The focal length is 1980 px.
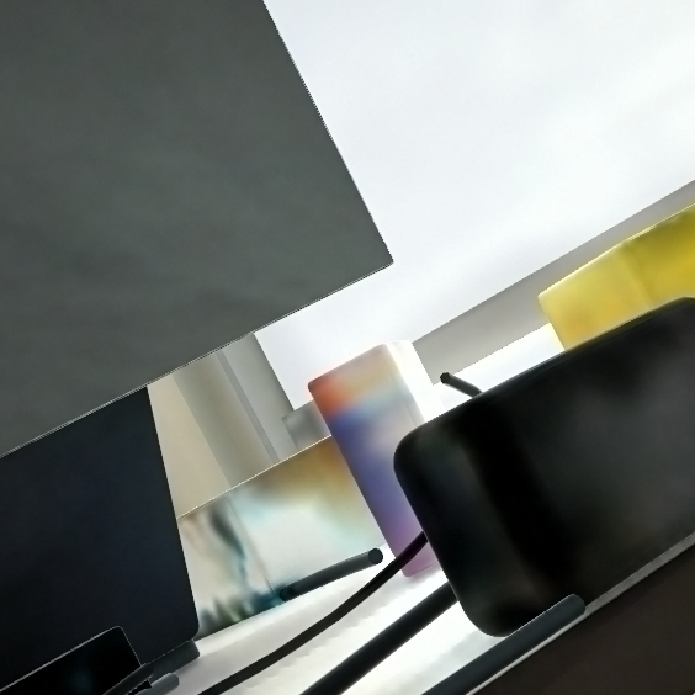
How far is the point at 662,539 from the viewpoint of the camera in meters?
0.438

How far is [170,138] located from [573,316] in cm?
22.7

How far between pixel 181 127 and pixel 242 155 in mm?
17

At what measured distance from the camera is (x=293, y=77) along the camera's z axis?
52.7cm

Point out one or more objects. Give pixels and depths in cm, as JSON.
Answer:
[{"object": "black rounded box", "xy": [523, 450], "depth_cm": 42.0}]

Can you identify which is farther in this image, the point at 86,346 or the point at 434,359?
the point at 434,359

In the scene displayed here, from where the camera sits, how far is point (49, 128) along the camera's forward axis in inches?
19.96

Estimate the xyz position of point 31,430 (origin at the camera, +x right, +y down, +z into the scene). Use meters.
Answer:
(-0.080, 0.021, 0.502)

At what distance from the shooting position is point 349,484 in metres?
1.063

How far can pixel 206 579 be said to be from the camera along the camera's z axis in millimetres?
1056

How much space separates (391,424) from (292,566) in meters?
0.293

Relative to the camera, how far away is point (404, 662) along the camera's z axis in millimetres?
504

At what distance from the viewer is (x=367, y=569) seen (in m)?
0.938

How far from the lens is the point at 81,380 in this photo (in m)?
0.505

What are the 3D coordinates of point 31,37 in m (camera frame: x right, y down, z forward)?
(-0.081, -0.079, 0.509)

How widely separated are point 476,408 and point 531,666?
0.056 meters

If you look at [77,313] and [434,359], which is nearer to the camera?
[77,313]

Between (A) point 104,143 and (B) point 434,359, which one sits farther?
(B) point 434,359
